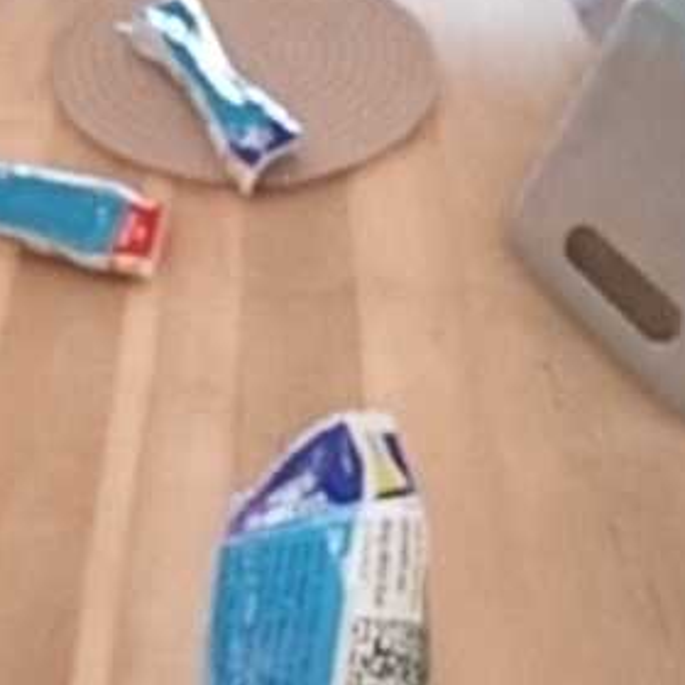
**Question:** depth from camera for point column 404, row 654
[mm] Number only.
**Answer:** 61

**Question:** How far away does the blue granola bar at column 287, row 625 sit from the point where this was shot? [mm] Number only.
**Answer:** 63

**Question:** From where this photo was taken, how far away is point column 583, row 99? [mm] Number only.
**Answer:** 211

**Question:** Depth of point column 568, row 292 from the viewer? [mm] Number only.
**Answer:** 226

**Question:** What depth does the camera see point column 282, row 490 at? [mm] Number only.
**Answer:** 85

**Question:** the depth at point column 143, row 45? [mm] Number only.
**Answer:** 303

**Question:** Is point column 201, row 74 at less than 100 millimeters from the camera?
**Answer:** No

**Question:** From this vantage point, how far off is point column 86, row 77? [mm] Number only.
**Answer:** 305

